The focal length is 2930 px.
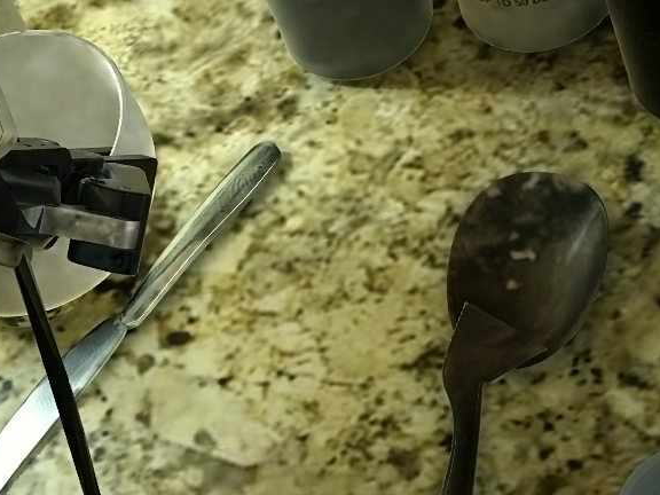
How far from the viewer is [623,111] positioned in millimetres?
1261

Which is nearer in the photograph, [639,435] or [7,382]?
[639,435]

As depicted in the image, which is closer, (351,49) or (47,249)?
(47,249)

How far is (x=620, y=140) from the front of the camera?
1251mm

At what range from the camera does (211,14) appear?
1.363m

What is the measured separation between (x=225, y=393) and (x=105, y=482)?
62 millimetres

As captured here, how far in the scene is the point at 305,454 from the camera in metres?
1.186

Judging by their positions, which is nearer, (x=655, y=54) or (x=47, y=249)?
(x=47, y=249)

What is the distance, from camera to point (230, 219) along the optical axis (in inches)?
50.11

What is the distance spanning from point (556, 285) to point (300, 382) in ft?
0.369

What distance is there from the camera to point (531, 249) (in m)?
1.213

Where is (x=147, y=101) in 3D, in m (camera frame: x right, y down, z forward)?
(-0.083, -0.067, 1.337)

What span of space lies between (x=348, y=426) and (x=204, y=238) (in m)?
0.124

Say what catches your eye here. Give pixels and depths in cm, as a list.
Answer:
- dark brown spoon (539, 250): 121.2 cm
- dinner knife (213, 220): 126.9 cm

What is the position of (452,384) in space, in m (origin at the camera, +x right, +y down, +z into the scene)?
(0.048, 0.054, 1.154)

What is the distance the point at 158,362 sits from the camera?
4.054 feet

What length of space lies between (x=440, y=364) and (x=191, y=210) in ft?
0.500

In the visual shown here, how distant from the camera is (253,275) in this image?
1254 millimetres
